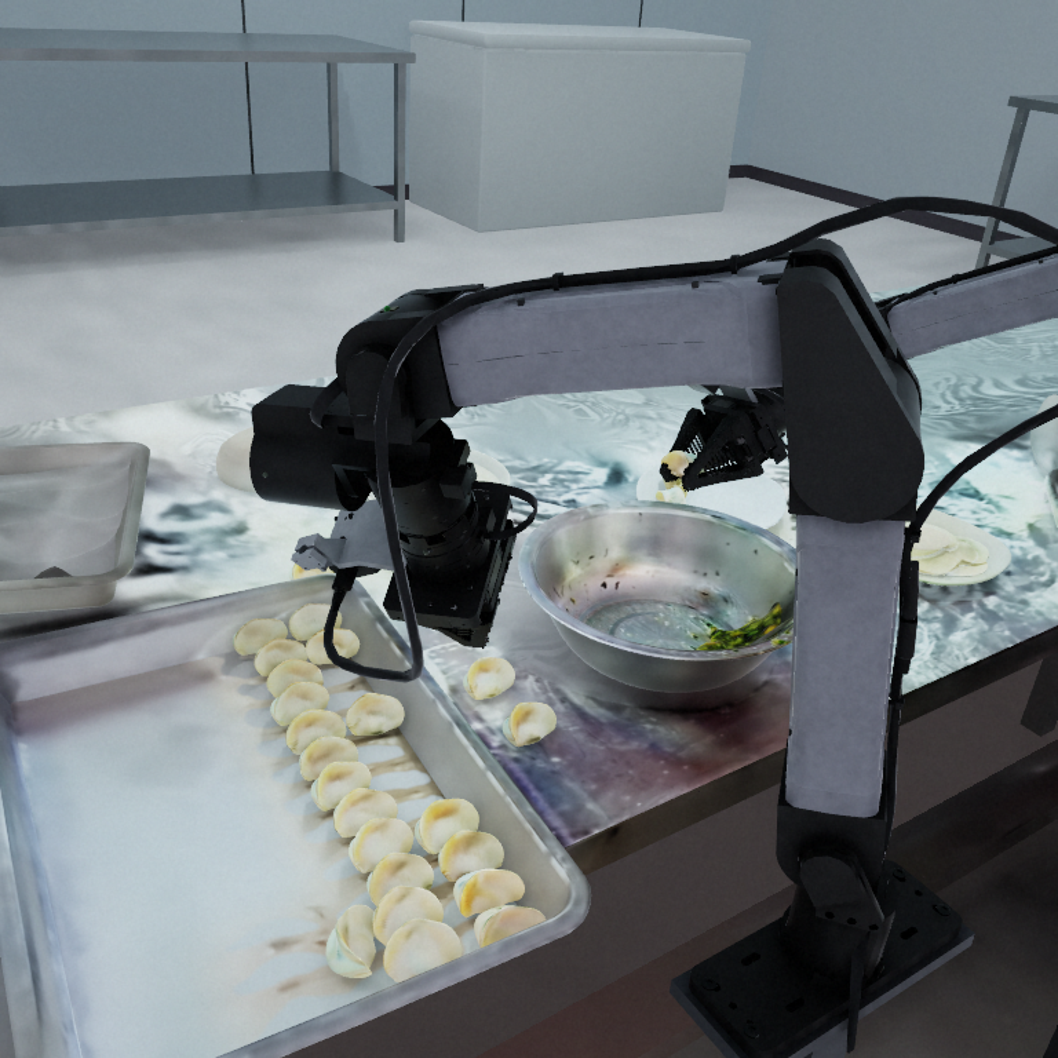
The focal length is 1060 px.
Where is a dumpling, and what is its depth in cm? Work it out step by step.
Pixel: (389, 715)
Opposite edges: (347, 714), (404, 714)
Apparent size = 404 - 347 = 57 px
True size ≈ 5.0 cm
Depth = focal length × true size / apparent size = 1060 × 5.0 / 57 = 93.0 cm
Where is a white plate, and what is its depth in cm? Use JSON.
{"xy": [993, 546], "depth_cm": 126.2}
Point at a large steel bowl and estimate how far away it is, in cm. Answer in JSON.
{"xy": [659, 598], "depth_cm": 113.1}
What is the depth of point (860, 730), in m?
0.601
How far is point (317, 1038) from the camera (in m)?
0.610
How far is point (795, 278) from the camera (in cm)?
48.6
